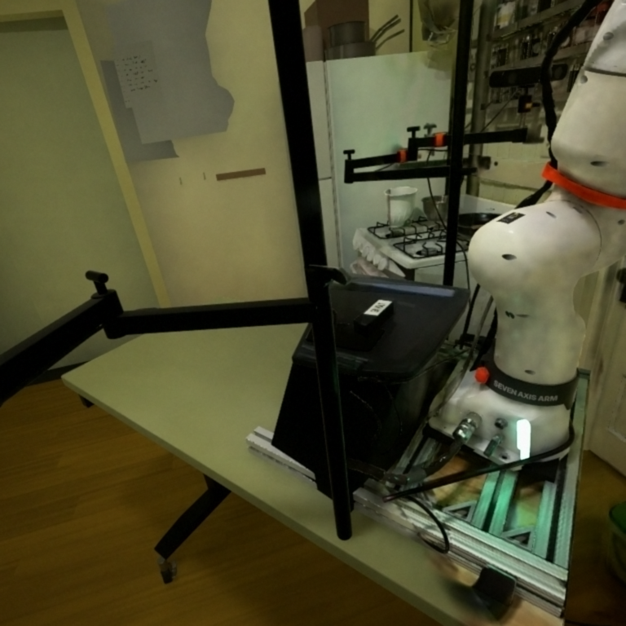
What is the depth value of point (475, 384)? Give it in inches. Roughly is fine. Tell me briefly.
From where the picture was taken, point (475, 384) is about 25 inches away.

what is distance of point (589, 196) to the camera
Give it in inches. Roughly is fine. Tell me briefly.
Point (589, 196) has a depth from the camera of 18 inches.

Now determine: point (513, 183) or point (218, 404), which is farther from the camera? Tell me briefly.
Comparing point (218, 404) and point (513, 183), the more distant object is point (513, 183).

